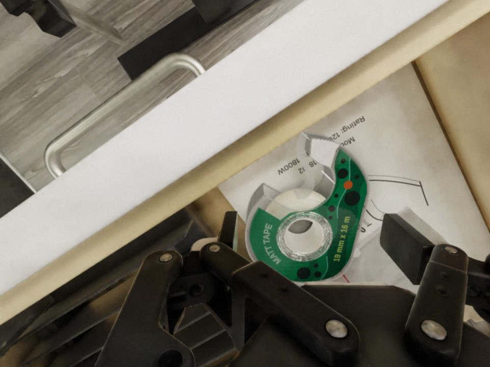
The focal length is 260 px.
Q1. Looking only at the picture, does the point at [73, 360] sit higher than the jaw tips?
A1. No.

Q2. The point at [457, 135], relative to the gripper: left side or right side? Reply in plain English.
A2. My answer: right.

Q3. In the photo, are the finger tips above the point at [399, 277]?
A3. Yes.

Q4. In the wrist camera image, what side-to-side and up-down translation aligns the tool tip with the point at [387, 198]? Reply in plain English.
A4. 0.060 meters to the right and 0.005 meters up should do it.

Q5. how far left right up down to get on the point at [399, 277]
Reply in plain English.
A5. It needs 0.078 meters to the right and 0.060 meters down.

